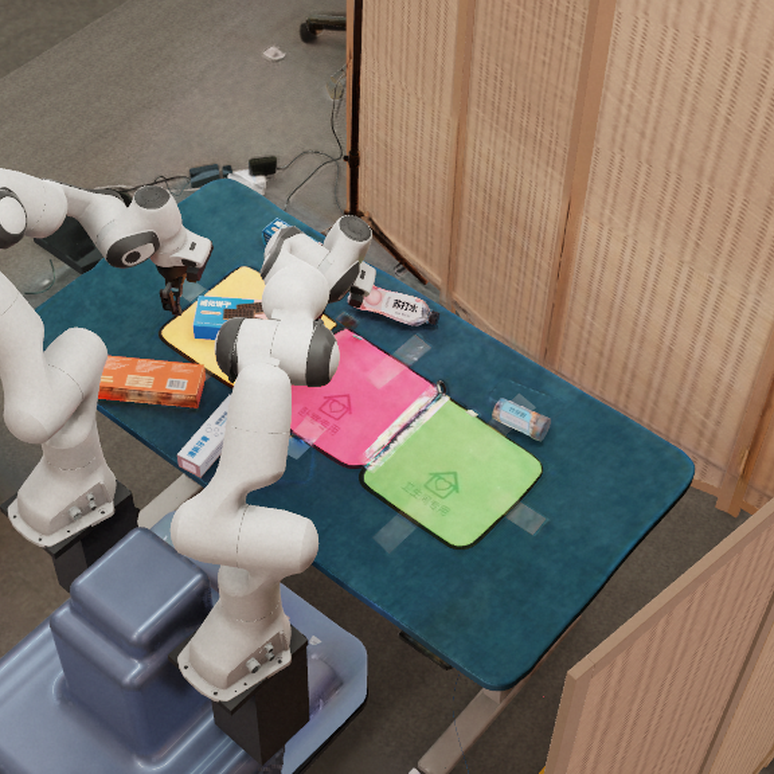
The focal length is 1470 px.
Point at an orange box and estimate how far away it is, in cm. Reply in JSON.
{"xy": [116, 376], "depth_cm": 316.2}
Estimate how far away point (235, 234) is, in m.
3.513
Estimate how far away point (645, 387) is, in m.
3.749
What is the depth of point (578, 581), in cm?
291.8
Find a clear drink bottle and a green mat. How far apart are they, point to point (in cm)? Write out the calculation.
Clear drink bottle: pixel (417, 307), depth ≈ 329.8 cm
Green mat: pixel (434, 465), depth ≈ 308.7 cm
Difference in the image plane ≈ 34.6 cm
Depth difference = 329.8 - 308.7 = 21.1 cm
Straight-line distance = √(difference in the image plane² + depth difference²) = √(34.6² + 21.1²) = 40.5 cm
